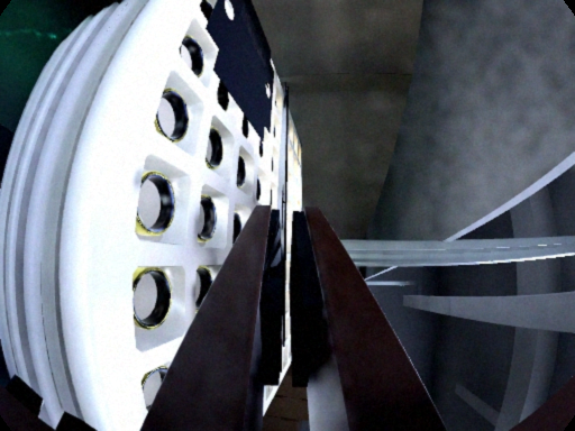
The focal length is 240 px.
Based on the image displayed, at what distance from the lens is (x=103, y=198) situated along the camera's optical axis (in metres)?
0.049

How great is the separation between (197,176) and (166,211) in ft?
0.063

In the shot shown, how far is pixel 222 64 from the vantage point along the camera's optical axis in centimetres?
10.8

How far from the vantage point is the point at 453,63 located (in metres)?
0.250

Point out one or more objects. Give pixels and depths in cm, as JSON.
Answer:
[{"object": "black notched sheet", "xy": [237, 67], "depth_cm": 12.6}, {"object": "stacked trays", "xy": [66, 71], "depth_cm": 8.7}]

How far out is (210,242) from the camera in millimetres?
123

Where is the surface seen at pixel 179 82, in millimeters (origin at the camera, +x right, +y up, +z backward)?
(-43, 53, -80)

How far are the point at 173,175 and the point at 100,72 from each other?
0.222 feet

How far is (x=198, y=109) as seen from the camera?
0.097 m

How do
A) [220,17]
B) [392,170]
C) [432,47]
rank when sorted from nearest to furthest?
[220,17] → [432,47] → [392,170]

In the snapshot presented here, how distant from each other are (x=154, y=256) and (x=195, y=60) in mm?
97

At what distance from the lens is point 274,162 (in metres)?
0.240

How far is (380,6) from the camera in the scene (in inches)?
12.27

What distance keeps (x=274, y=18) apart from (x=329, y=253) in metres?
0.521

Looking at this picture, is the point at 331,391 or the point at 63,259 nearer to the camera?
the point at 331,391

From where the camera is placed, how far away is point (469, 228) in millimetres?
276

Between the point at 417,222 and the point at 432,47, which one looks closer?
the point at 432,47

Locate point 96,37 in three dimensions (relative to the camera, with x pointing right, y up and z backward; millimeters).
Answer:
(-134, 125, -97)
